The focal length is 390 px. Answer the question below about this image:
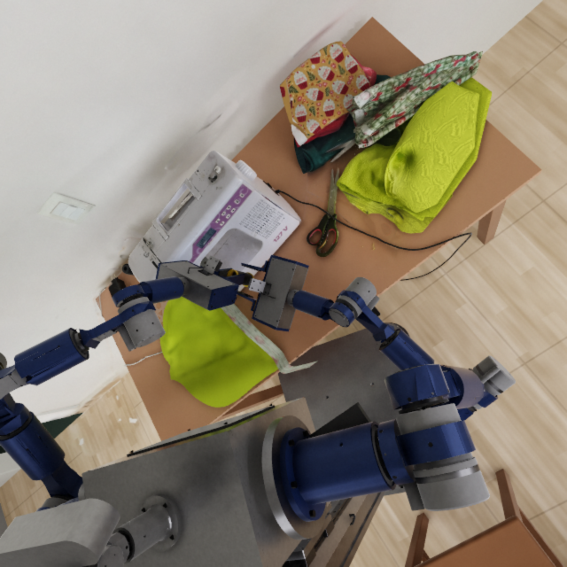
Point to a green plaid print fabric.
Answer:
(415, 82)

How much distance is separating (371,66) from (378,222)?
1.422 ft

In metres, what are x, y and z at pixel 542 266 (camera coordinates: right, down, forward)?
(0.999, -0.067, 1.507)

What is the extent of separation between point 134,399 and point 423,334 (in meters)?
1.671

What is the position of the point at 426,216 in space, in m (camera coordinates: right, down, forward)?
(0.348, -0.163, 0.952)

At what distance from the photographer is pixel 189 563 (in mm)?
506

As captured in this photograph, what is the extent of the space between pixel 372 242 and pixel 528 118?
1094 mm

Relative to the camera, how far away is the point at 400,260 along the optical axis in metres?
0.981

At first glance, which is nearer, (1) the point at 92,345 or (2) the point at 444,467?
(2) the point at 444,467

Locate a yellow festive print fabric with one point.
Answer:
(325, 93)

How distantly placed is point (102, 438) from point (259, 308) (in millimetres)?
2022

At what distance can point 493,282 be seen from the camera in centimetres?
157.1

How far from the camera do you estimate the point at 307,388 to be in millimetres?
1483

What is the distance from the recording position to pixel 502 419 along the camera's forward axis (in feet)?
4.968

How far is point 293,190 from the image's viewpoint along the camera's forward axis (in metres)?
1.125

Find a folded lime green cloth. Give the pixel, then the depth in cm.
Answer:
(363, 174), 101.4 cm

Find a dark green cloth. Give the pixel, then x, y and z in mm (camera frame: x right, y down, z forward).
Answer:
[305, 154], at (61, -360, 1091)

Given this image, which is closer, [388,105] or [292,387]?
[388,105]

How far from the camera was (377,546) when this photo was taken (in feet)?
5.448

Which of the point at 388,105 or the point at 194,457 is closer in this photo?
the point at 194,457

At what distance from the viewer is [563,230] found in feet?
4.889
